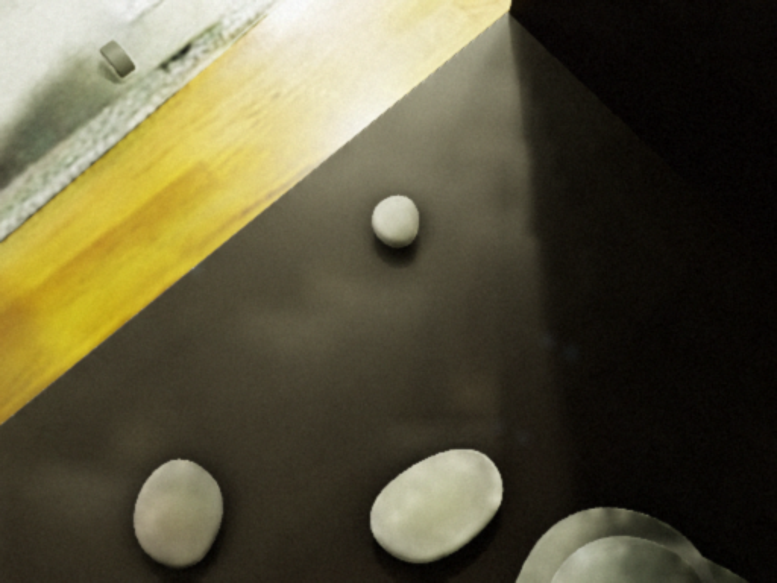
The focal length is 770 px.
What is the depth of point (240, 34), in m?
1.171
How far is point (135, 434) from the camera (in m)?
0.313
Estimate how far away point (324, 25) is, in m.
1.186
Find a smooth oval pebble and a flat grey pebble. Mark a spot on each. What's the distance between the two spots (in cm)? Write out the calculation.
Smooth oval pebble: pixel (451, 518), depth ≈ 29.1 cm
Flat grey pebble: pixel (175, 518), depth ≈ 29.3 cm
Difference across the image ≈ 10.5 cm
Depth difference = 29.3 − 29.1 = 0.2 cm
Total distance = √(difference across the image² + depth difference²) = √(10.5² + 0.2²) = 10.5 cm
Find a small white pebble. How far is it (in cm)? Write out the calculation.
Position in the image: (398, 217)
Opposite edges: (395, 196), (395, 247)
Size in pixels = 247 − 196 = 51 px
True size ≈ 2.2 cm
Depth = focal length × true size ÷ size in pixels = 770 × 2.2 ÷ 51 = 33.2 cm
